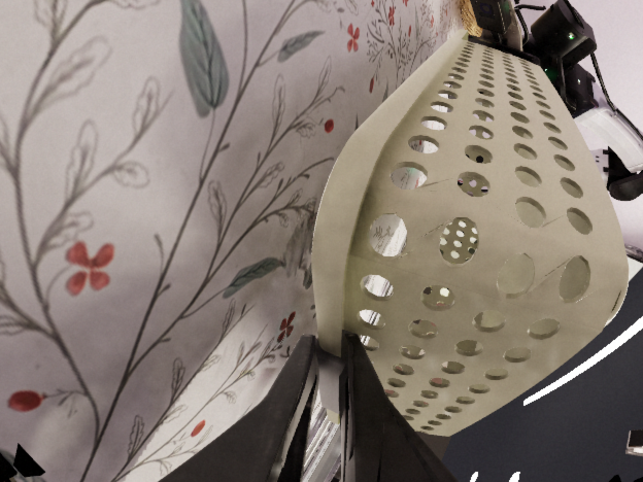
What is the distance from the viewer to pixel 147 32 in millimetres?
45

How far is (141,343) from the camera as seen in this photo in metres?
0.067

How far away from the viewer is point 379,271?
0.073m

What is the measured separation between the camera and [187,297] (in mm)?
79

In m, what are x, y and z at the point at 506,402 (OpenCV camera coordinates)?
(0.073, 0.064, 0.099)

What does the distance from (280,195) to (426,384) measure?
3.53 inches

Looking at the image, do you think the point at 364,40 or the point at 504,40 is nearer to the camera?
the point at 364,40

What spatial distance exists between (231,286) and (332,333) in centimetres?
3.6

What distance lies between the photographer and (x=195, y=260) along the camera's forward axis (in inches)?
3.08

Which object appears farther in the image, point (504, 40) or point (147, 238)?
point (504, 40)

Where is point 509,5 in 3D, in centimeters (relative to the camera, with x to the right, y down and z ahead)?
(18.9, -23.5, 21.4)

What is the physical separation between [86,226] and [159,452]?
8.1 centimetres

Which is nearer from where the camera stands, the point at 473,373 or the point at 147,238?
the point at 147,238

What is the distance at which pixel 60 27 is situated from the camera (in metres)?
0.030

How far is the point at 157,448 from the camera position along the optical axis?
0.257ft

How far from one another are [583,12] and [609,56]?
11.5 centimetres

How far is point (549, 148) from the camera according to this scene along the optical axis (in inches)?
3.31
